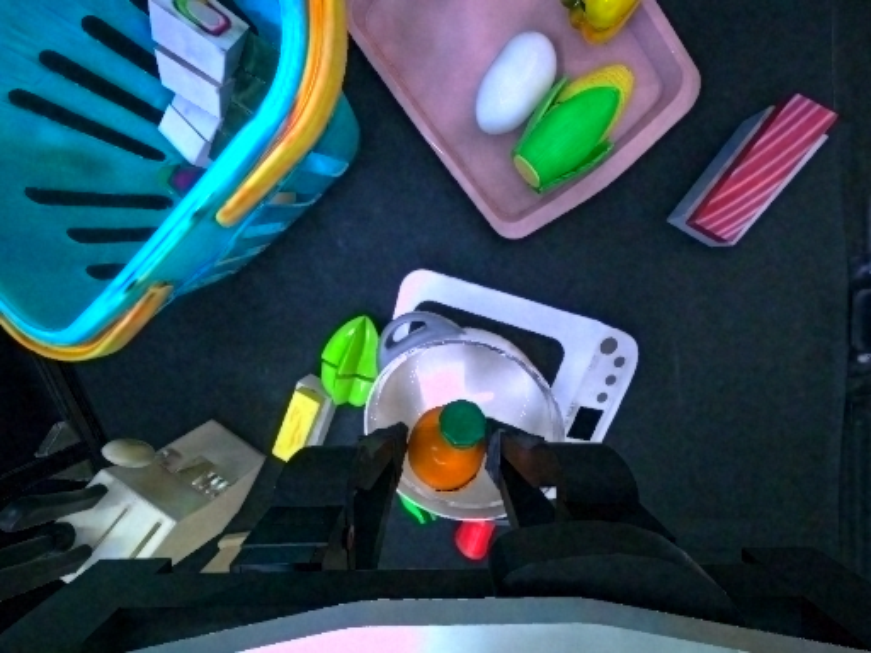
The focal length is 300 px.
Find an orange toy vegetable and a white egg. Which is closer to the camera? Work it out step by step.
Orange toy vegetable: pixel (434, 461), depth ≈ 12.3 cm
White egg: pixel (499, 94), depth ≈ 17.9 cm
Compare the depths: 12.3 < 17.9
Closer to the camera: orange toy vegetable
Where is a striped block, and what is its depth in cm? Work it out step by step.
Location: (754, 164)
Opposite edges: (740, 151), (780, 185)
Size in pixels = √((780 − 740)² + (185 − 151)²) = 52 px
Actual size ≈ 2.9 cm
Depth = focal length × actual size ÷ size in pixels = 300 × 2.9 ÷ 52 = 16.7 cm
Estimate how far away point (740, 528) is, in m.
0.248
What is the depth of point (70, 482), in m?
0.347
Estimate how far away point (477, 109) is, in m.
0.193
